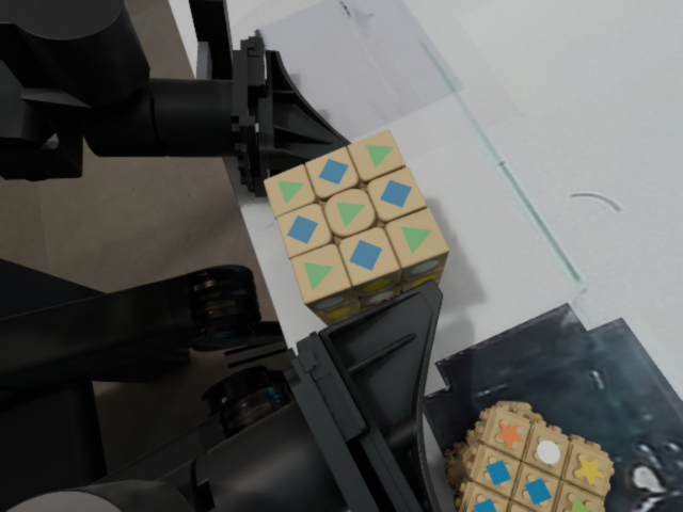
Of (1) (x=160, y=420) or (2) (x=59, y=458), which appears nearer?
(2) (x=59, y=458)

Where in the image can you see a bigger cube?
(367, 204)

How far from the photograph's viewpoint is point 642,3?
0.359 metres

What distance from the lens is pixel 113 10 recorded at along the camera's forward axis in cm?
21.8

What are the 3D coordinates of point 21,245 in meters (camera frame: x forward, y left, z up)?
(1.348, 1.076, 0.034)

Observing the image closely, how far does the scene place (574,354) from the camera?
276 millimetres

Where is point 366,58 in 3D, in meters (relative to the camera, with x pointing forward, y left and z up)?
(0.392, -0.025, 0.194)

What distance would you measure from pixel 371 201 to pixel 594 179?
19.6 centimetres

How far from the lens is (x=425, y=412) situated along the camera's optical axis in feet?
0.921

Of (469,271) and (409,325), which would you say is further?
(469,271)

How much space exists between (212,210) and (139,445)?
0.690 m

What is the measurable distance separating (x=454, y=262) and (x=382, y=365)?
129mm

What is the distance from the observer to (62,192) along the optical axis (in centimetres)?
139.4

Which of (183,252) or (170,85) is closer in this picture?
(170,85)

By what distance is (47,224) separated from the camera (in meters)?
1.359

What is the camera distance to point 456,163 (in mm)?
339

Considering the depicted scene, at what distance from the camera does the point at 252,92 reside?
29.3 centimetres

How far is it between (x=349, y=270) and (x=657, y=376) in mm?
219
